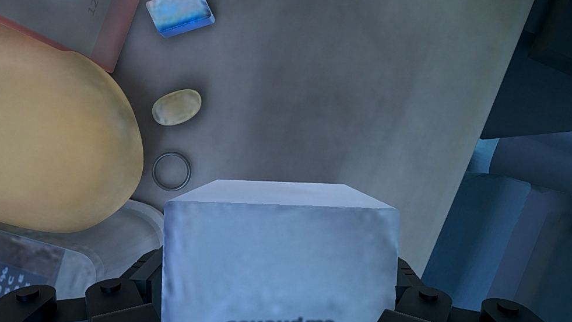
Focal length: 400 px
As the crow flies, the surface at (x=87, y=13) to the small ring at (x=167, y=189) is 10.8 centimeters.
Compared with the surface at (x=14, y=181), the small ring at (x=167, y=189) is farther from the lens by 7.1 centimeters.
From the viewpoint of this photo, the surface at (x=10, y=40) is 19.2 centimeters away.
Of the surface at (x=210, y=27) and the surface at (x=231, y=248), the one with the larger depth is the surface at (x=210, y=27).
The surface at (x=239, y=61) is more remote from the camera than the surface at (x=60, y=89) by 6.6 centimeters.
